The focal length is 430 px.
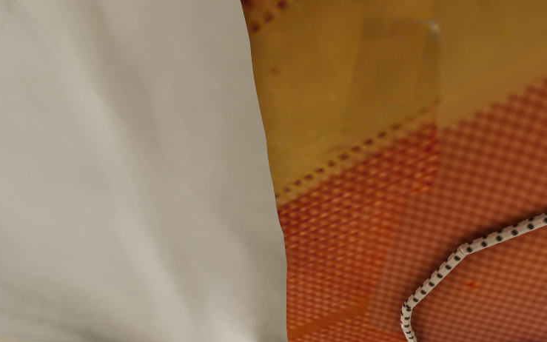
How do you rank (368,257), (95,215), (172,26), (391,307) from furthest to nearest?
(391,307) → (368,257) → (95,215) → (172,26)

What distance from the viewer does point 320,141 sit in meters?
0.196

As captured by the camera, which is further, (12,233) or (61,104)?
(12,233)

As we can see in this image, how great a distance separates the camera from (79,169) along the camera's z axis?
0.562 feet

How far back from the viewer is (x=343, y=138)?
7.63 inches

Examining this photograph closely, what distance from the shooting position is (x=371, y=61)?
0.173 m

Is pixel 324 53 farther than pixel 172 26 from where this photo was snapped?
Yes

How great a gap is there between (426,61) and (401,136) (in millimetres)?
33

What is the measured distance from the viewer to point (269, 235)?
0.509 ft

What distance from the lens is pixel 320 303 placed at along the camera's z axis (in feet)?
0.851

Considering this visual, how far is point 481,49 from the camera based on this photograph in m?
0.166

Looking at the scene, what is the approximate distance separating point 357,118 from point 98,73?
104 mm

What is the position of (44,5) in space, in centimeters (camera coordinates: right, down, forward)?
(-7.7, -5.5, 14.5)

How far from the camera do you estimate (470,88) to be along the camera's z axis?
0.175 metres

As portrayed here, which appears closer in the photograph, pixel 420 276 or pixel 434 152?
pixel 434 152

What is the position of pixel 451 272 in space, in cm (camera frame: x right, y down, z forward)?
(9.5, 5.5, 23.3)

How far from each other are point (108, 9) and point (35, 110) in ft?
0.186

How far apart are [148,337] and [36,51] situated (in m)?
0.131

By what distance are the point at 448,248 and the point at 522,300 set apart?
0.192ft

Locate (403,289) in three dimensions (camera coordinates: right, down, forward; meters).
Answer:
(0.073, 0.067, 0.245)

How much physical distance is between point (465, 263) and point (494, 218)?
1.26 inches

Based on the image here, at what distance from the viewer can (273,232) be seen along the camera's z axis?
154 mm

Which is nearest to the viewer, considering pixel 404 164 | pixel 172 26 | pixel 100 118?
pixel 172 26
